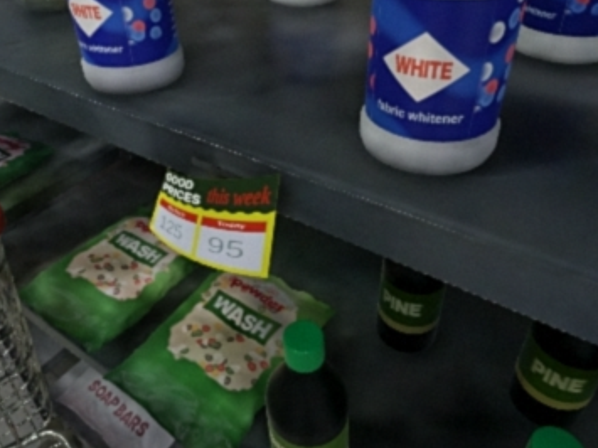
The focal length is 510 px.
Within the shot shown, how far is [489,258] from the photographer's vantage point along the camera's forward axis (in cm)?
21.0

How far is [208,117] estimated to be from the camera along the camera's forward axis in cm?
29.1

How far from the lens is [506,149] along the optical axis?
0.26 m

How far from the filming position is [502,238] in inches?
8.22

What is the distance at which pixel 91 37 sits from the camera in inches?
11.39

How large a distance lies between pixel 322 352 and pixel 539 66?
0.837ft

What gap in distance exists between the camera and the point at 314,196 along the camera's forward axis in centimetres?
24.6

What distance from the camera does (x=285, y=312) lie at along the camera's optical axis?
0.63 m

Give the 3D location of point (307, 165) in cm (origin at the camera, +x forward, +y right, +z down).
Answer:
(25.0, 0.3, -3.0)

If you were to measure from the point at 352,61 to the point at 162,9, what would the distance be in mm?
133

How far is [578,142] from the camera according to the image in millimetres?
264

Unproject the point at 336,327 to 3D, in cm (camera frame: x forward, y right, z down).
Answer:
(66.2, 4.4, 12.7)

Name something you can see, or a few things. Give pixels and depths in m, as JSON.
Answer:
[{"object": "green detergent pack", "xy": [112, 298], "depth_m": 0.644}]
